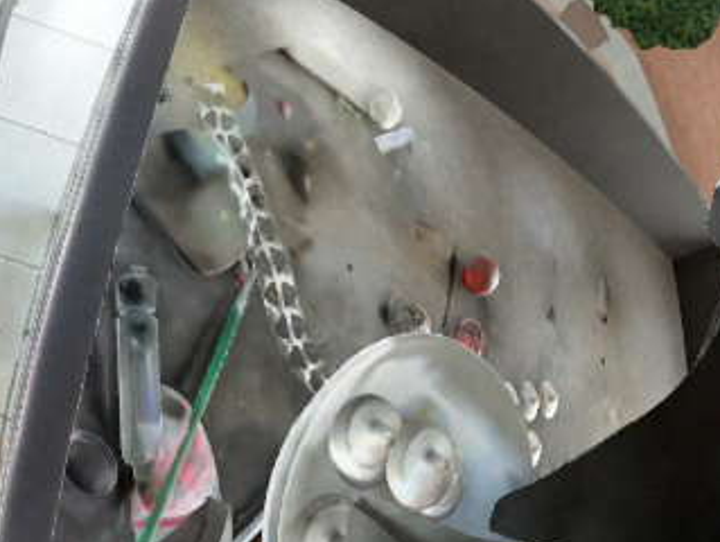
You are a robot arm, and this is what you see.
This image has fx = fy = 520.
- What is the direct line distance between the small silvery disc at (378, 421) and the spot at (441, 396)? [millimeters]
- Around 32 millimeters.
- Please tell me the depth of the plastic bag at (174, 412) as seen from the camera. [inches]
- Around 8.0 inches.
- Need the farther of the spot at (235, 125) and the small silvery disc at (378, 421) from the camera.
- The spot at (235, 125).
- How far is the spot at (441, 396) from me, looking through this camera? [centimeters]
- Around 17.2 centimeters.
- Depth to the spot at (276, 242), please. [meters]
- Around 0.256 meters.
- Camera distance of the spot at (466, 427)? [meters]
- Around 0.176 meters.
